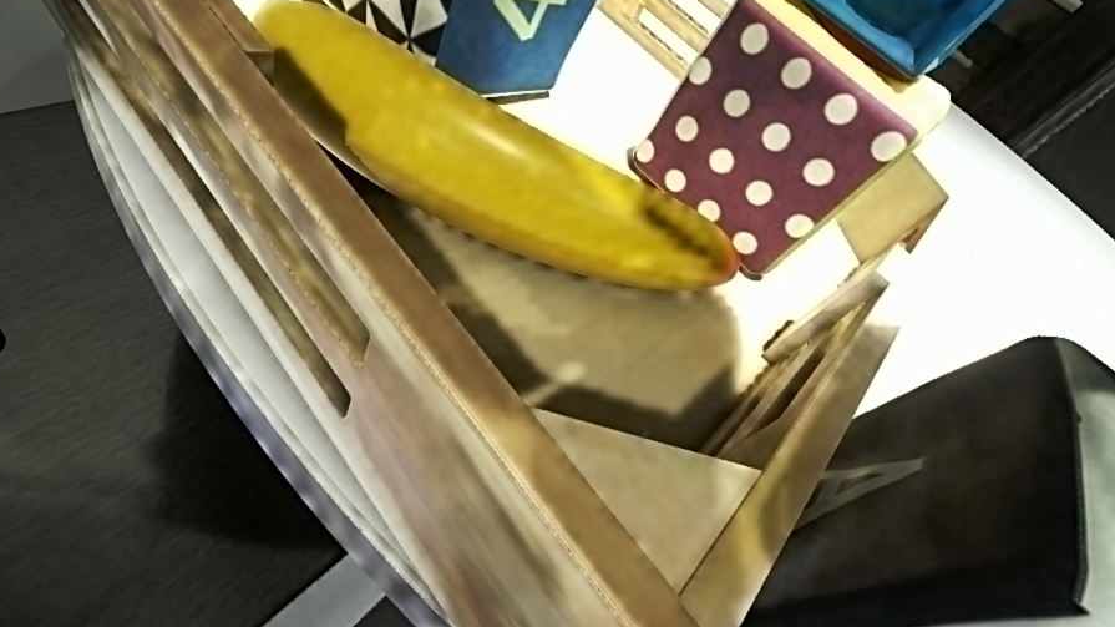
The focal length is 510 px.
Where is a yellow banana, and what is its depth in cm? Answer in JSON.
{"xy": [409, 111], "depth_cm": 13.1}
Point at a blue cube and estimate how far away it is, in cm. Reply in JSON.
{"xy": [915, 3], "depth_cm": 15.9}
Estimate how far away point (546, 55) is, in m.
0.21
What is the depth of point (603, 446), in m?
0.07
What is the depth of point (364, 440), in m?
0.10
